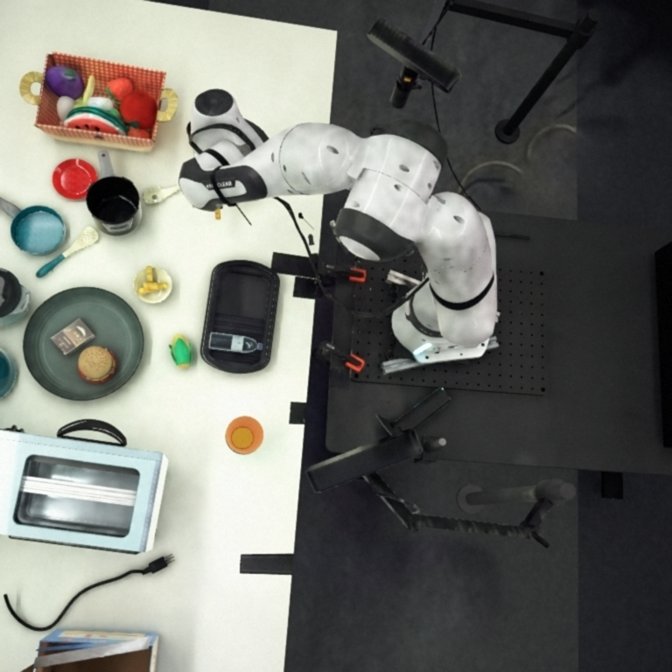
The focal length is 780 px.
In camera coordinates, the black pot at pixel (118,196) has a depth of 1.77 m.
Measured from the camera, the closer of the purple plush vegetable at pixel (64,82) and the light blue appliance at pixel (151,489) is the light blue appliance.
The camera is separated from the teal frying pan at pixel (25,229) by 1.73 m.
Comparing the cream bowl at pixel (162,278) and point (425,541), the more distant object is point (425,541).
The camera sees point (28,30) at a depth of 1.84 m.
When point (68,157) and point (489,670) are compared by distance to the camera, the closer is point (68,157).
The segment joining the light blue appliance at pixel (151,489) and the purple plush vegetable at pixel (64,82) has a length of 0.91 m.
